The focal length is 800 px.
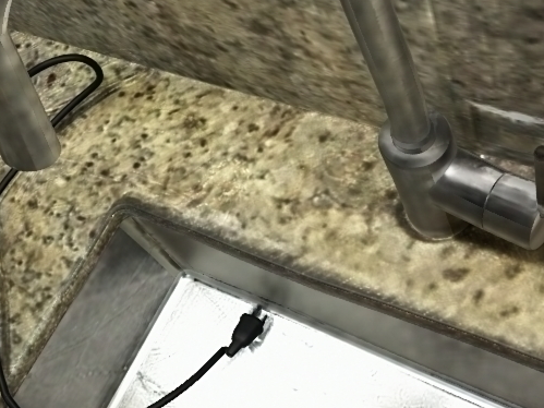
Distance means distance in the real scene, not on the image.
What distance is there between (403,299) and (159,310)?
30.6 cm

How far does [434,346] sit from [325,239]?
0.114 meters

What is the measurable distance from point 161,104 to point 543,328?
0.376 m

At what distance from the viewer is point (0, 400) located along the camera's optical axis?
0.627 metres

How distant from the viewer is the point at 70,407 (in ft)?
2.329

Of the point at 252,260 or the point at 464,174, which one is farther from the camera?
the point at 252,260

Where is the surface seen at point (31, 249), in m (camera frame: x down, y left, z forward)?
(0.040, 0.210, 0.685)

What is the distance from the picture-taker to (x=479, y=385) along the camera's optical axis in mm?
643

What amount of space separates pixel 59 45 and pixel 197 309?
302mm

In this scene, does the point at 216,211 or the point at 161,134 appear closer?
the point at 216,211

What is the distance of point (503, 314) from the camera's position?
533 millimetres

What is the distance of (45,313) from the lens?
64.8 cm

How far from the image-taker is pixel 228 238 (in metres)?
0.627

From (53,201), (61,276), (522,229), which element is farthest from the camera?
(53,201)

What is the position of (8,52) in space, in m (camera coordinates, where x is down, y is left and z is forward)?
(-0.070, 0.122, 0.363)

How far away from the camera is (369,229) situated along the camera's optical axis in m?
0.592

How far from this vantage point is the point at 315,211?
61.4 cm
